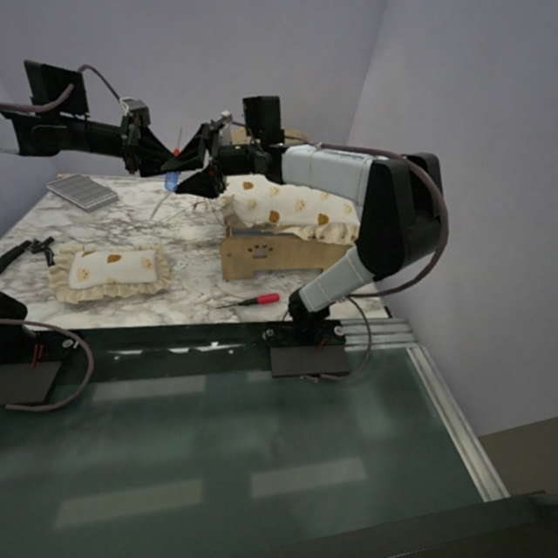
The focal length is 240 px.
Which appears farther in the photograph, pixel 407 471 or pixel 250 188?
pixel 250 188

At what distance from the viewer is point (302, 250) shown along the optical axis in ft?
2.174

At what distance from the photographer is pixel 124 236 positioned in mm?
776

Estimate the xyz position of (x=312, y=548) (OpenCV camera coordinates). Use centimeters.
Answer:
(5.1, 41.1, 36.7)

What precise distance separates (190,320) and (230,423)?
0.256m

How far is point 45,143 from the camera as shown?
1.273ft

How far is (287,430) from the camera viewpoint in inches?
18.50

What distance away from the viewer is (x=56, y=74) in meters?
0.386

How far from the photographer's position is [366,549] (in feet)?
1.219

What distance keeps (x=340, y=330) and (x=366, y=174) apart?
16.31 inches

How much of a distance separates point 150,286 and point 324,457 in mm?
557

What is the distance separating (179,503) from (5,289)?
65.4 centimetres

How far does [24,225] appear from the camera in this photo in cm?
75.7

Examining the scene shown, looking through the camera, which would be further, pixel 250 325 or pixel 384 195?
pixel 250 325

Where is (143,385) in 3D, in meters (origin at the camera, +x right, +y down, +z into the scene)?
(-0.277, 0.218, 0.492)

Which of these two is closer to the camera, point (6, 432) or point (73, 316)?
point (6, 432)

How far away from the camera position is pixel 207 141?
44.5cm
